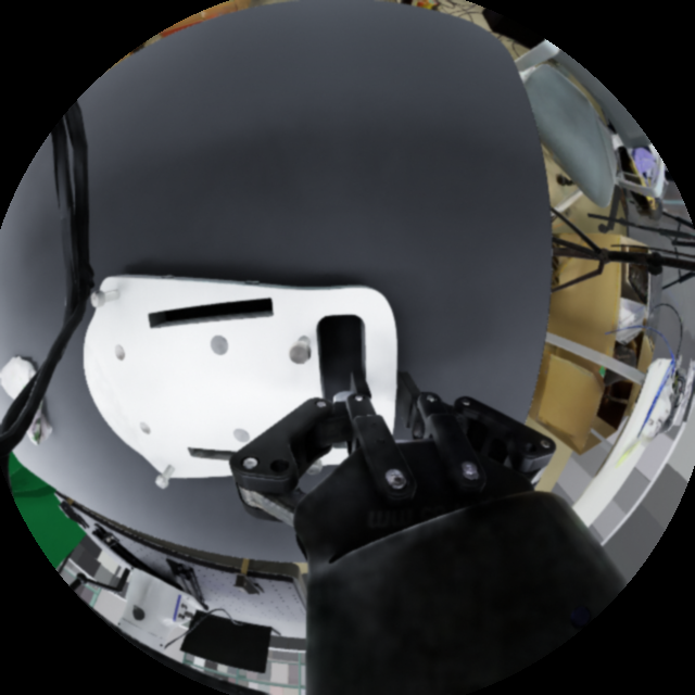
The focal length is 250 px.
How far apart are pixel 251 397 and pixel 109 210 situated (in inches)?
8.27

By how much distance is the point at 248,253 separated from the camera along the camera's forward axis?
15.1cm

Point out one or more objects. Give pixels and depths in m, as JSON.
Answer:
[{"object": "white board", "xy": [188, 430], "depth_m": 0.165}]

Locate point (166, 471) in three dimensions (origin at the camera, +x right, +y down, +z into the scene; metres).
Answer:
(-0.162, 0.112, 0.167)

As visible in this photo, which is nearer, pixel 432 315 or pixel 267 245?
pixel 267 245

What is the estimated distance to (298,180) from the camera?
0.138 meters

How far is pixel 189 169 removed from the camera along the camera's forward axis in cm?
12.6

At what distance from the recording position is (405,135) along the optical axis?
0.130m

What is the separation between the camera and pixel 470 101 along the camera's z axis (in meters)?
0.118

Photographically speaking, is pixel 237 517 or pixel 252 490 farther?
pixel 237 517

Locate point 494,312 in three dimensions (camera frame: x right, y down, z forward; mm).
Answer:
(116, -28, 174)

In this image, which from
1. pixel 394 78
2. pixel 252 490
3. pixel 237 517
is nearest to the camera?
pixel 252 490

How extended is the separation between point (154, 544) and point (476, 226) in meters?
0.677

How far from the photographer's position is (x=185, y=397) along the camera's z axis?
0.156m

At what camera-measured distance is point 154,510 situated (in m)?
0.233

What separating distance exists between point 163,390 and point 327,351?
5.11 inches

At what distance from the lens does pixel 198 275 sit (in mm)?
152

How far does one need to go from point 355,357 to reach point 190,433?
0.144 m
